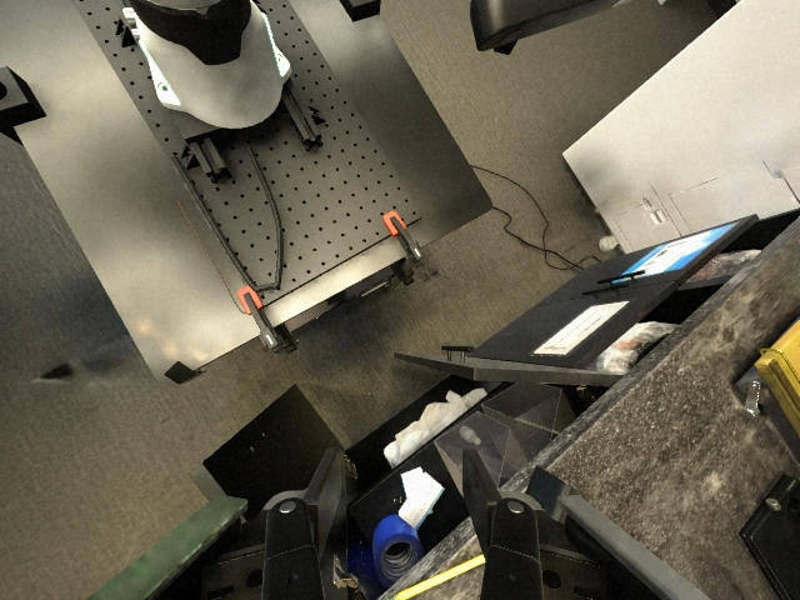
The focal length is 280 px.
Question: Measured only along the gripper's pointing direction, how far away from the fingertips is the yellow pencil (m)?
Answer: 0.21

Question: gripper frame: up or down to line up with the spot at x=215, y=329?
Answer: up

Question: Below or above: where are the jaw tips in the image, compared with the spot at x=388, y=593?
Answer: Above.

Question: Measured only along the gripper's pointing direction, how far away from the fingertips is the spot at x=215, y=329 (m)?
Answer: 0.27

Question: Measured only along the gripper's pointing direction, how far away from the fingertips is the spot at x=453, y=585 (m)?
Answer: 0.23

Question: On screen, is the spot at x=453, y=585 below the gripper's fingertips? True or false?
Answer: True.

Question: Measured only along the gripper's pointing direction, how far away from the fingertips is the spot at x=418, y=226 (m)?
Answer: 0.36

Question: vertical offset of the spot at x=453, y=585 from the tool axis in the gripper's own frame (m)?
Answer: down by 0.28

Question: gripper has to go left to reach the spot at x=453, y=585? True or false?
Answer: False.

